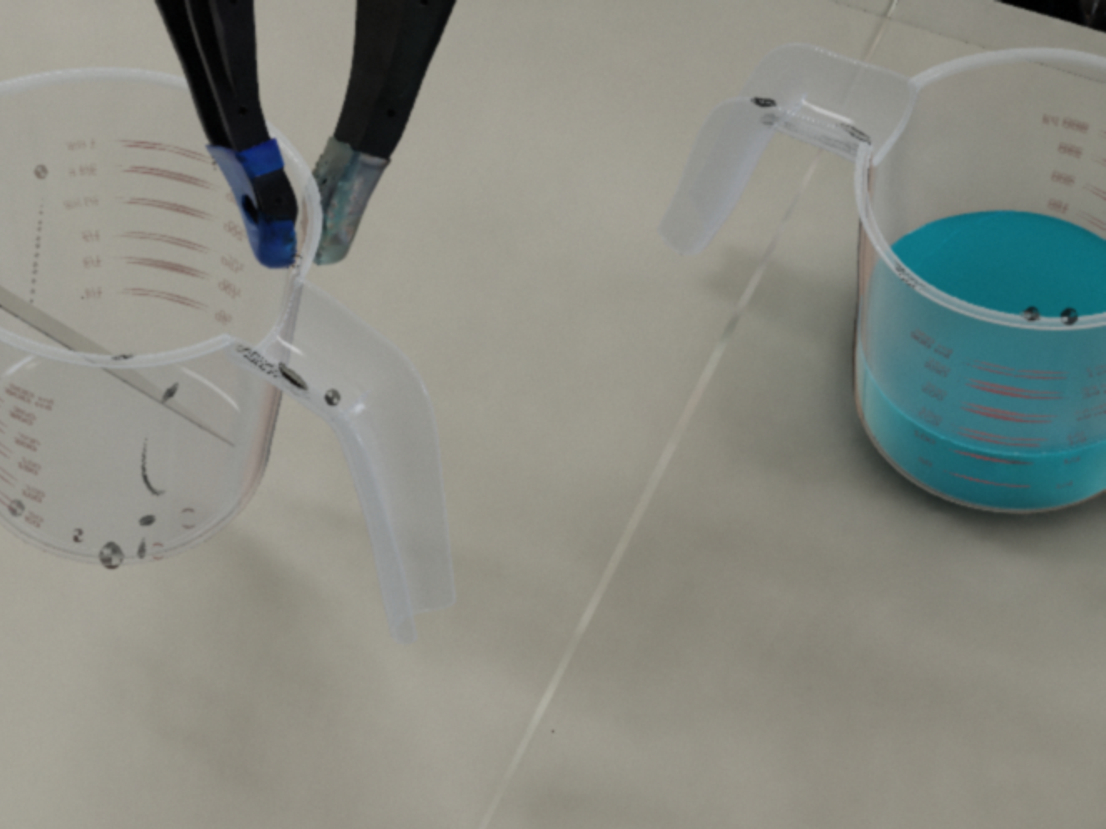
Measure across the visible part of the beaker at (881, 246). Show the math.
Real size ≈ 9.7 cm
Edge pixels: (881, 66), (881, 455)
Size in pixels = 455 - 66 = 389 px
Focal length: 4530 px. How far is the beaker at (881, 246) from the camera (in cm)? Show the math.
Distance from the camera = focal length * real size / size in pixels = 4530 * 9.7 / 389 = 113.0 cm
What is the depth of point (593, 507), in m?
1.122
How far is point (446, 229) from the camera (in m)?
1.182
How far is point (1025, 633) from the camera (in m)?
1.099
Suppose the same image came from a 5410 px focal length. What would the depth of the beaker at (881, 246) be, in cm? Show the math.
Distance from the camera = focal length * real size / size in pixels = 5410 * 9.7 / 389 = 134.9 cm
